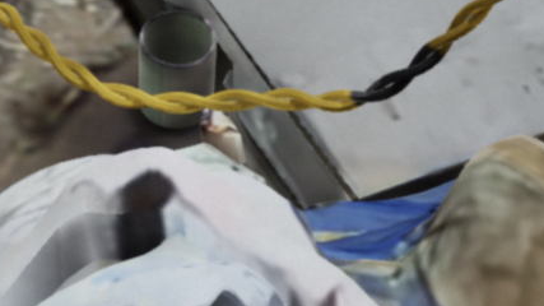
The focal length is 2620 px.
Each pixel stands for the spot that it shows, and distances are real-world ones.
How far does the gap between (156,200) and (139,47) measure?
0.194 m

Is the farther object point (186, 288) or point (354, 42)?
point (354, 42)

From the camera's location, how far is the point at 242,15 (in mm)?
1240

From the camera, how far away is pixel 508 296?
3.575ft

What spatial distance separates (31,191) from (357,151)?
0.155 m

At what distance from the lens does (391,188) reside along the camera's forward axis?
3.854ft

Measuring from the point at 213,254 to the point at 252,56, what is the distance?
0.677 ft

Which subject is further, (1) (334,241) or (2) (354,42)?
(2) (354,42)

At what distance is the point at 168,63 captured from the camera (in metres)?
1.258

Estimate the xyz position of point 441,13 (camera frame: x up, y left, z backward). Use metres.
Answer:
(0.066, -0.080, -1.246)

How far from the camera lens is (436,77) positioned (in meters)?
1.219

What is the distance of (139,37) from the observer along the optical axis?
4.201ft

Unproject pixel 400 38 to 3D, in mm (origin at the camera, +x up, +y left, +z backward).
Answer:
(53, -60, -1234)

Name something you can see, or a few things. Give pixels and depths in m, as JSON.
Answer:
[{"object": "white crumpled sheet", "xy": [153, 293], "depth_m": 0.965}]

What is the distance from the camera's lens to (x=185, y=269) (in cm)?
99.1

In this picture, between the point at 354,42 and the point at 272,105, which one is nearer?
the point at 272,105

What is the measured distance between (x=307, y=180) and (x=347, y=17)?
10.0 cm

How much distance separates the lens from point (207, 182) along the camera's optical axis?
3.448 ft
